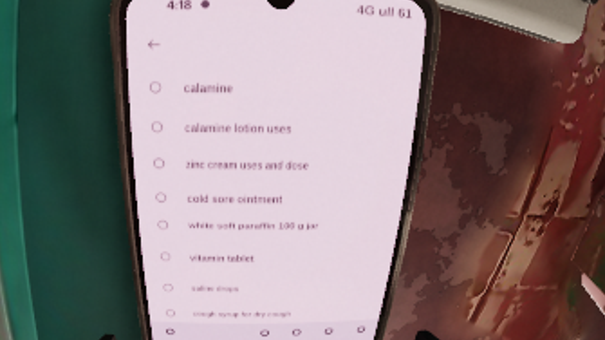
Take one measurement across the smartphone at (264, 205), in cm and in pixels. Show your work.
Actual size ≈ 7.6 cm
Edge pixels: (124, 205), (413, 205)
Size in the image = 413 - 124 = 289 px
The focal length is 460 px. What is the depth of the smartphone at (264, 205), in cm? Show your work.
Distance = focal length · actual size / size in the image = 460 · 7.6 / 289 = 12.1 cm
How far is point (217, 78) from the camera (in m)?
0.10
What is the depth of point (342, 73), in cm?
10.5
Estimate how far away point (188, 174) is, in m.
0.11
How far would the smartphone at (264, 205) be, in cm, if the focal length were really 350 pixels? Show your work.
Distance = focal length · actual size / size in the image = 350 · 7.6 / 289 = 9.2 cm
